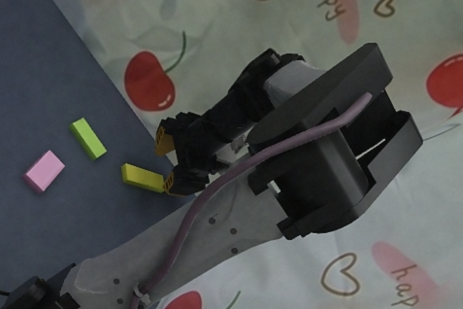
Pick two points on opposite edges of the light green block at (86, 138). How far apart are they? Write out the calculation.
Actual span ≈ 6.3 cm
Edge pixels: (75, 121), (99, 156)
Span in the image = √((99 - 75)² + (156 - 121)²) = 42 px
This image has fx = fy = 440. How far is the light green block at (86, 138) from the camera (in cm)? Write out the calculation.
Depth = focal length × actual span / span in the image = 440 × 6.3 / 42 = 66.0 cm
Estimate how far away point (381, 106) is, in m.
0.368
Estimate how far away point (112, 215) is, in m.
0.682
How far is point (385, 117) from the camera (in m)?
0.372
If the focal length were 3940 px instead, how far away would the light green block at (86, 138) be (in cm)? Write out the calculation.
Depth = focal length × actual span / span in the image = 3940 × 6.3 / 42 = 591.0 cm
